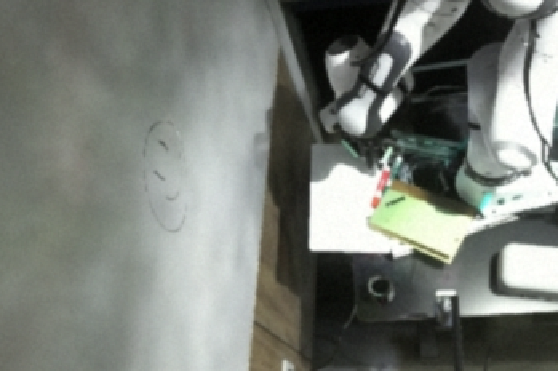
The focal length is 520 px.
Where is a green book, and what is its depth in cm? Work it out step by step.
Position in the image: (430, 227)
Opposite edges: (380, 201), (464, 236)
Size in pixels = sqrt((464 - 380)^2 + (236 - 201)^2) = 91 px
True size ≈ 21.9 cm
Depth = focal length * true size / size in pixels = 520 * 21.9 / 91 = 125.1 cm
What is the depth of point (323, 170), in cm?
136.3
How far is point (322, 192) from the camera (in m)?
1.340
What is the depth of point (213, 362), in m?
1.130
